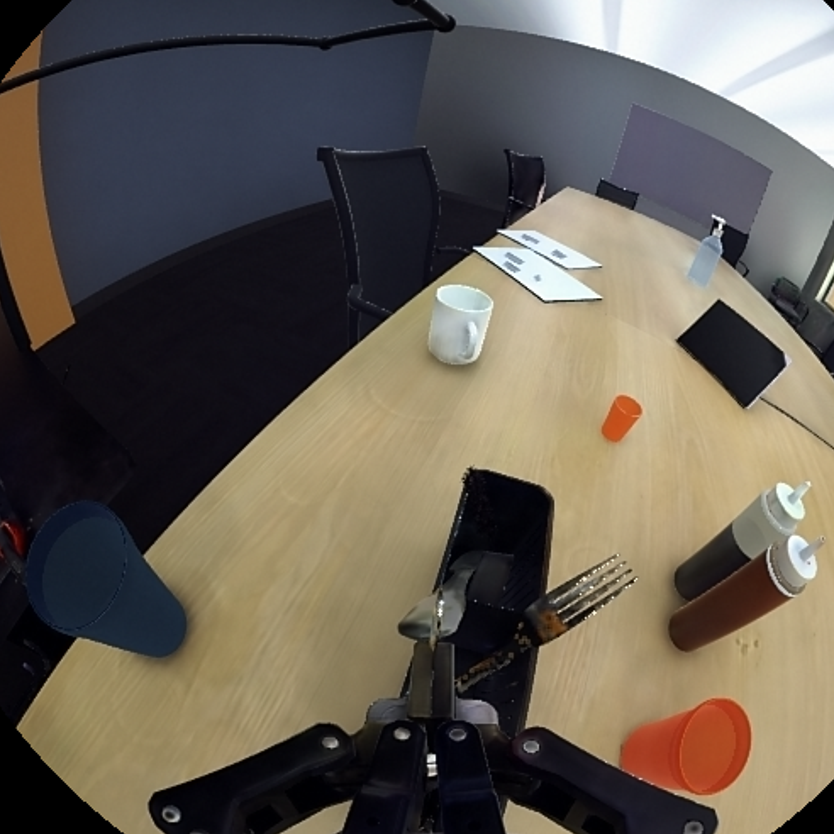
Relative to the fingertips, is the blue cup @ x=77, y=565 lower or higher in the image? higher
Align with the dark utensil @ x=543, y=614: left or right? right
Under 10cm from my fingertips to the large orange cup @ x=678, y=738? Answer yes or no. no
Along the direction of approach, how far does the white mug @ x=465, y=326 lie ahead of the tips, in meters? approximately 0.376m
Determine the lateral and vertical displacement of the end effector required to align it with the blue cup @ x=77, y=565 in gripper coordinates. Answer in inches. 9.8in to the left and 0.9in down
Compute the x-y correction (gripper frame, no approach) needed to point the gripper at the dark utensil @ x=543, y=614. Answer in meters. 0.053m to the right and 0.020m down
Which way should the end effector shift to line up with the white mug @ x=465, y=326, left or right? right
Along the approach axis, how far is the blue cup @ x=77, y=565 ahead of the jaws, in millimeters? approximately 32mm
